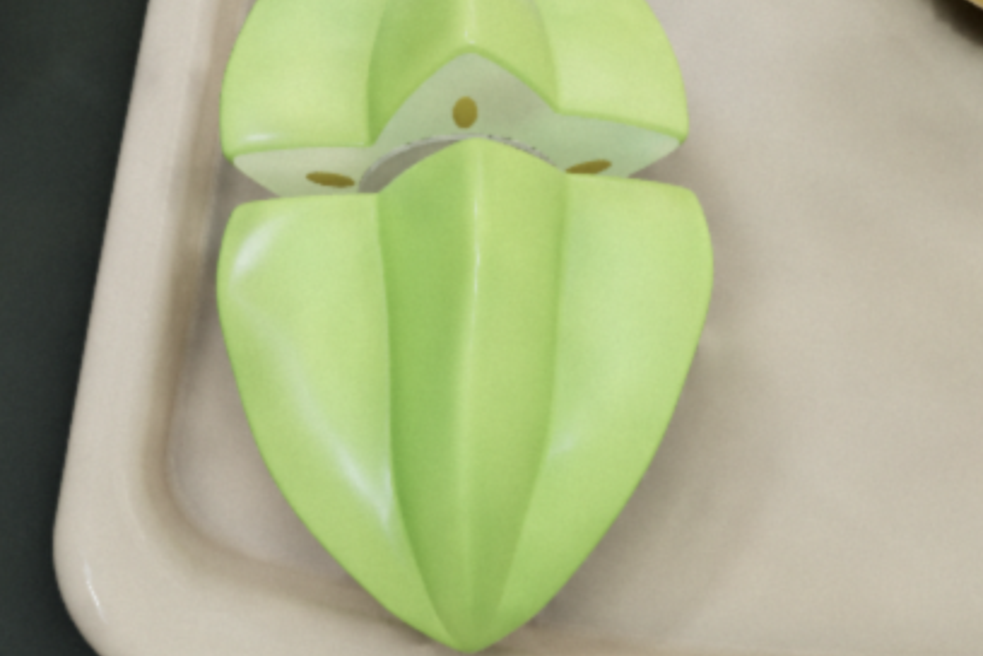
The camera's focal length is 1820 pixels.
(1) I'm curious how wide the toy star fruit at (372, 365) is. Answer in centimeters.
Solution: 4.6 cm
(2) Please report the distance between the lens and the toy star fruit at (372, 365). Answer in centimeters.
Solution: 18.6 cm
